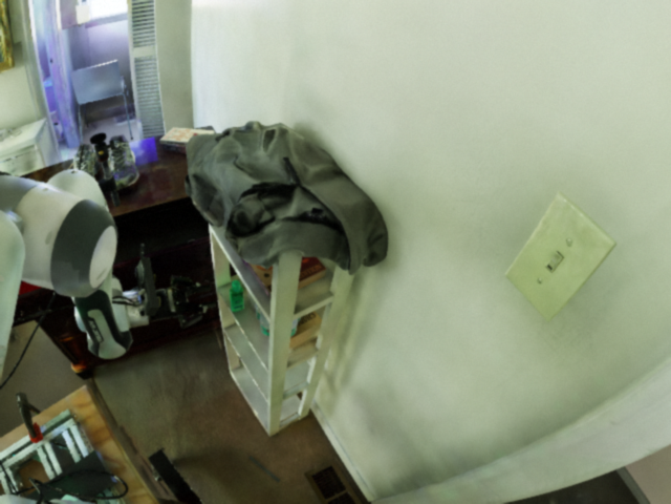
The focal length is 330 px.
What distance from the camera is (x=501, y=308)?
38.1cm

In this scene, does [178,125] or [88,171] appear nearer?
[88,171]

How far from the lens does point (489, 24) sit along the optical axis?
0.28 meters

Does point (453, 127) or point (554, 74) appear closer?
point (554, 74)

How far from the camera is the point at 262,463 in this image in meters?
1.09

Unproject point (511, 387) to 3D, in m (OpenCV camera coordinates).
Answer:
(0.241, 0.186, 0.388)

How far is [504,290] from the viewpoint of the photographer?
371 mm

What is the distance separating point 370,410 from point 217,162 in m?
0.69

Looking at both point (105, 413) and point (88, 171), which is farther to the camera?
point (105, 413)

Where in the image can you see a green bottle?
(236,301)

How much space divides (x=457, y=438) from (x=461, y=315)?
0.26 metres

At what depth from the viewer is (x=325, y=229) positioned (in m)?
0.51

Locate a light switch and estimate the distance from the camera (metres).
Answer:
(552, 288), 0.306 metres

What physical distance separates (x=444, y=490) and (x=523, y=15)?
81.4 centimetres

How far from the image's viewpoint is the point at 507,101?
0.972 ft

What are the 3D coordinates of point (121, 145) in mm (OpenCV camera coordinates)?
(-684, -340, 878)

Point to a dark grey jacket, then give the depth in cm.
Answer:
[263,167], 55.9 cm

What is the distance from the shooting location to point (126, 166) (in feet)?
2.91

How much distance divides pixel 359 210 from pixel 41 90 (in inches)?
89.54

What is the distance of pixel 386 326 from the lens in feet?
2.08
